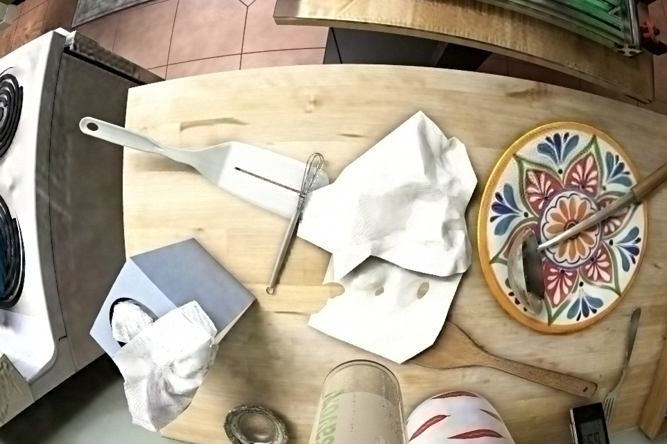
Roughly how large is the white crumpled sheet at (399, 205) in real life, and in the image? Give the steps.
True span ~ 27.0 cm
Opposite edges: (339, 339), (436, 125)
Span in the image = sqrt((436 - 339)**2 + (339 - 125)**2) = 235 px
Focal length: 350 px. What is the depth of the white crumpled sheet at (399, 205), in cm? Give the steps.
Distance = focal length * true span / span in the image = 350 * 27.0 / 235 = 40.2 cm
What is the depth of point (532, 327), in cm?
39.8
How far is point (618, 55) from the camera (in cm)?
40.6
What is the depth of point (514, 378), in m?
0.429
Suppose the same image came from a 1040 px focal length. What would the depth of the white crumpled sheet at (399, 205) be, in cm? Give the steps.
Distance = focal length * true span / span in the image = 1040 * 27.0 / 235 = 119.5 cm
